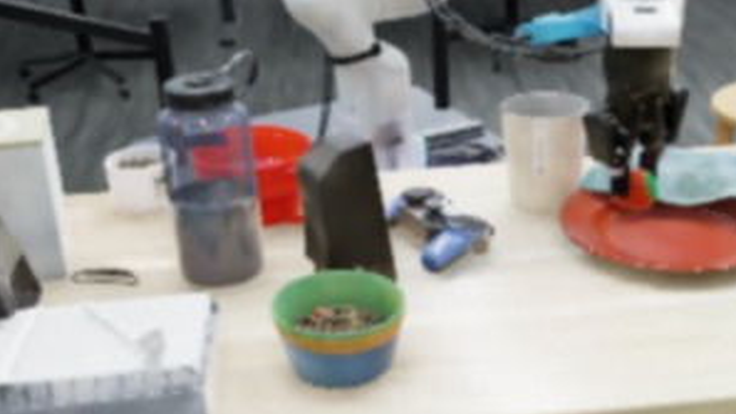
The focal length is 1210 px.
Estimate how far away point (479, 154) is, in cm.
200.6
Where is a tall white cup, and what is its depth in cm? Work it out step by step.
Position in the image: (538, 184)
Edges: (505, 156), (584, 156)
Apparent span = 584 - 505 = 79 px
Actual span ≈ 8.9 cm
Depth = focal length × actual span / apparent span = 1210 × 8.9 / 79 = 136.3 cm
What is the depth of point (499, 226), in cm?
136.6
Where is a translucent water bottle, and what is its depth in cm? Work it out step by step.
Position in the image: (201, 162)
Edges: (201, 111), (223, 287)
Apparent span = √((223 - 201)² + (287 - 111)²) = 177 px
Actual span ≈ 18.2 cm
Depth = focal length × actual span / apparent span = 1210 × 18.2 / 177 = 124.4 cm
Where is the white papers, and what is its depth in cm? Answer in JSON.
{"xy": [65, 358], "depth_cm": 99.3}
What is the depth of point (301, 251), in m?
1.320
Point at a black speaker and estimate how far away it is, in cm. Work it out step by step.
Position in the image: (333, 229)
Edges: (302, 218), (383, 203)
Apparent span = √((383 - 302)² + (218 - 203)²) = 82 px
Actual span ≈ 8.2 cm
Depth = focal length × actual span / apparent span = 1210 × 8.2 / 82 = 121.0 cm
